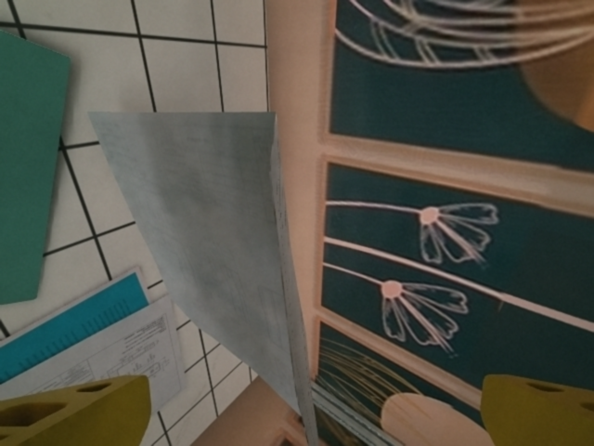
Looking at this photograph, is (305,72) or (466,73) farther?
(305,72)

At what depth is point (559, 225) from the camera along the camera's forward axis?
0.318m

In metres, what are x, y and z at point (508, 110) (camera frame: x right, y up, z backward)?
(0.222, 0.118, -0.308)

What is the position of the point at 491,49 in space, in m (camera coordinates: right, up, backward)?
(0.198, 0.176, -0.298)

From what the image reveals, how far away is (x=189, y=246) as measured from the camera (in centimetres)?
21.5

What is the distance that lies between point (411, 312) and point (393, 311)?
0.108 feet

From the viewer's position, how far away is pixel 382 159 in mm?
413

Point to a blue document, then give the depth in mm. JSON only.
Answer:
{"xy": [48, 342], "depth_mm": 326}

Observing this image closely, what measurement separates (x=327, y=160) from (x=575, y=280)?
0.342m

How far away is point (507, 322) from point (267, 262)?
39.8 centimetres

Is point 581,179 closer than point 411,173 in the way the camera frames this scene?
Yes

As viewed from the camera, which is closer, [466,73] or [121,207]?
[466,73]

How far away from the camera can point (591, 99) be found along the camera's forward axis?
0.268m

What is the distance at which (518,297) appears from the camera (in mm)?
371

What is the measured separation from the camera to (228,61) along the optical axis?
1.329ft

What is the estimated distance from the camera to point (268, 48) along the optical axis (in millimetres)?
460

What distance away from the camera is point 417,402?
1.807 ft

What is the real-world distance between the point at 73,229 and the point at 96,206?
32 millimetres
